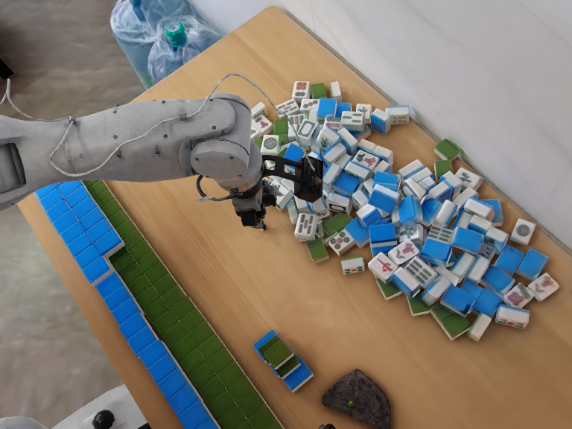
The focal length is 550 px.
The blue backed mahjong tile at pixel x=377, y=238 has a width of 43 millimetres.
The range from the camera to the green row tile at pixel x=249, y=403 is 855 millimetres.
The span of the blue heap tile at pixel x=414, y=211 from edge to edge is 36 millimetres.
